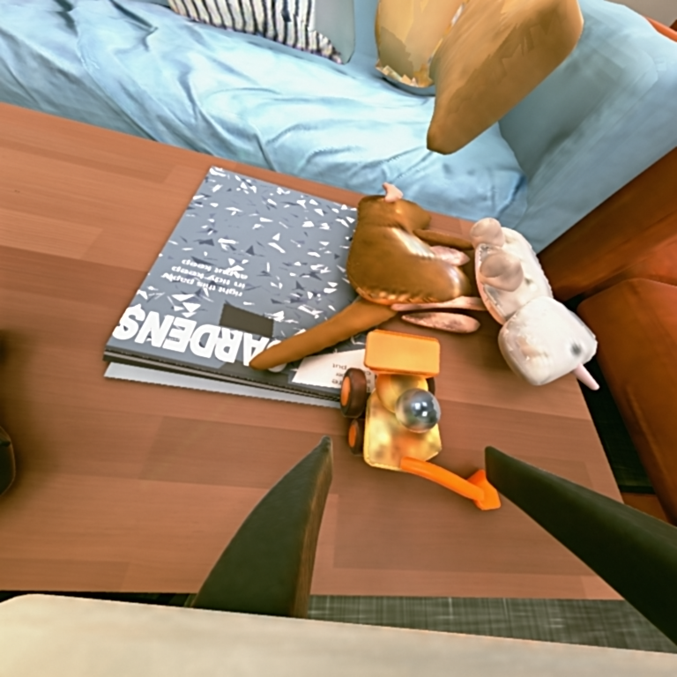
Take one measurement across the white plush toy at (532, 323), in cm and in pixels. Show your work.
Physical span ≈ 17.6 cm
Opposite edges: (469, 234), (567, 372)
Span in the image = √((567 − 469)² + (372 − 234)²) = 169 px
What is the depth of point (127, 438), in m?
0.174
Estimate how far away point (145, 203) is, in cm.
27.0
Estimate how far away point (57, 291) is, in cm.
20.9
